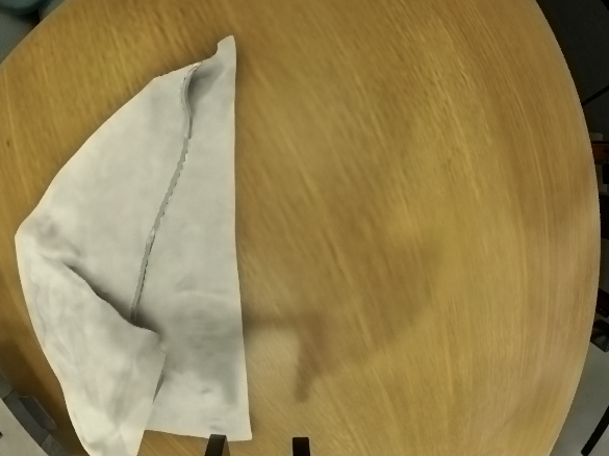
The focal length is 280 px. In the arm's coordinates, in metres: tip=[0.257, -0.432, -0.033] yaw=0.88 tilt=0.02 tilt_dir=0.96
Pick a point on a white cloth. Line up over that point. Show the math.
White cloth: pixel (171, 295)
Going straight down, the gripper lands at: (261, 407)
Gap right in the image ≈ -0.036 m
Gap up in the image ≈ 0.066 m
Image right, in the arm's axes = (cos(yaw), sin(yaw)) = (cos(0.88), sin(0.88)) = (0.637, 0.771)
Image up, in the arm's axes = (-sin(yaw), cos(yaw)) = (-0.771, 0.637)
Move = gap right * image right + gap up * image up = -0.036 * (0.637, 0.771) + 0.066 * (-0.771, 0.637) = (-0.074, 0.014) m
Target = tip + move = (0.257, -0.432) + (-0.074, 0.014) = (0.183, -0.418) m
Length of the move = sqrt((-0.074)^2 + 0.014^2) = 0.075 m
Lined up before the move (within 0.02 m)? 0.075 >= 0.02, so no
